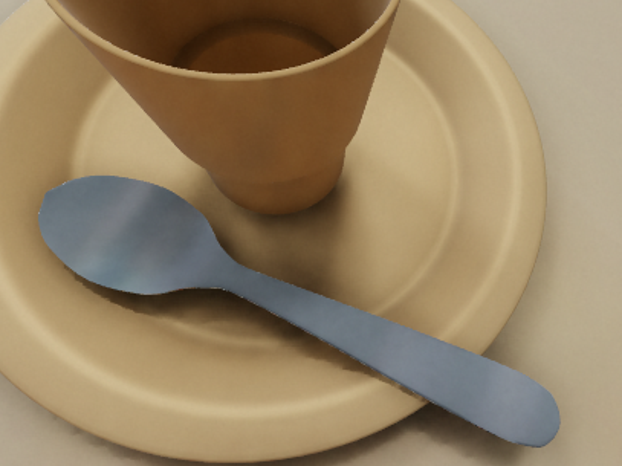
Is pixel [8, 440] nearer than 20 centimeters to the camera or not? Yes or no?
Yes.
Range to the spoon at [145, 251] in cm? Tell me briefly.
Roughly 11 centimeters from the viewpoint.
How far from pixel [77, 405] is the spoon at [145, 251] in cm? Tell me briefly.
About 4 centimeters.
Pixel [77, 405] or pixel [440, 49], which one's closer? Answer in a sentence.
Pixel [77, 405] is closer.
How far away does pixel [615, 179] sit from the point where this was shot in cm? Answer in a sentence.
That's 12 centimeters.
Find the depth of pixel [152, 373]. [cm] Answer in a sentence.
It's roughly 10 centimeters from the lens.
